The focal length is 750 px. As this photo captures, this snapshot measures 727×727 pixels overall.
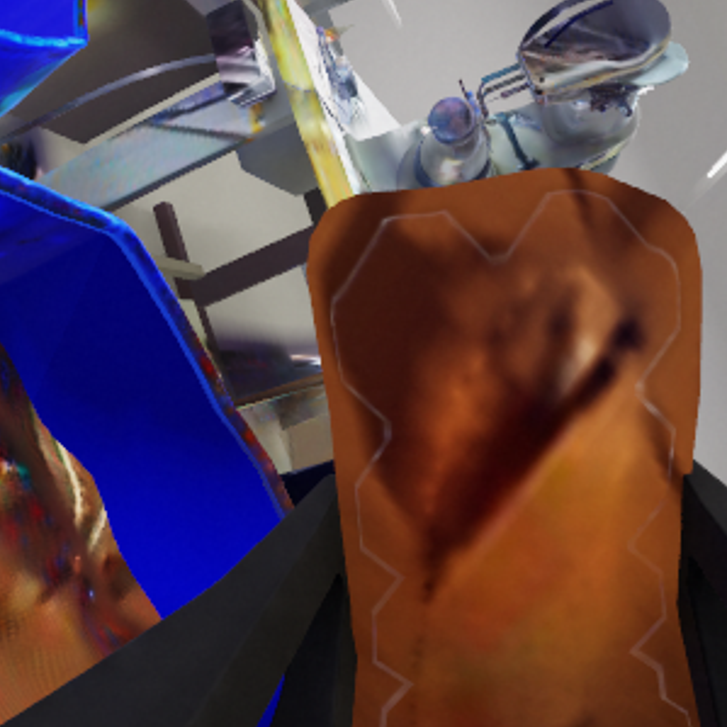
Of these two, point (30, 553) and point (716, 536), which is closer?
point (716, 536)

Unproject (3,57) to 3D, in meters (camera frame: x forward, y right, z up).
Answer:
(0.355, -0.202, 0.151)

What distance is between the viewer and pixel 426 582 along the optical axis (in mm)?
101

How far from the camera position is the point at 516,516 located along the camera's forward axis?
0.10m

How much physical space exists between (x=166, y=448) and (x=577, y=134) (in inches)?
32.13

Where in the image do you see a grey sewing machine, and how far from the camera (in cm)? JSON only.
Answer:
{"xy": [606, 44], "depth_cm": 76.9}

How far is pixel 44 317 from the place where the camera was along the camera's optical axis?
1.469ft

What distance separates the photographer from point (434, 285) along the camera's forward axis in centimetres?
8.6

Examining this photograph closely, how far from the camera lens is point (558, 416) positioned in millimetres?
92

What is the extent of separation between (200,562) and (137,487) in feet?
0.23

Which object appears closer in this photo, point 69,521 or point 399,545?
point 399,545

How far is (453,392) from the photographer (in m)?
0.09

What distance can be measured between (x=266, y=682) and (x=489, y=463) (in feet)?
0.13

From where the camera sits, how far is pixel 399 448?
0.09 m

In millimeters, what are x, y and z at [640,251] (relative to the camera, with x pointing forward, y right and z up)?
(84, 33, 13)

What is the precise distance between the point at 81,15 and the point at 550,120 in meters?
0.81

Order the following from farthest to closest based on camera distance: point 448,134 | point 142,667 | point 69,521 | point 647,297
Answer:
point 448,134 > point 69,521 > point 647,297 > point 142,667

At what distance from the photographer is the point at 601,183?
81 millimetres
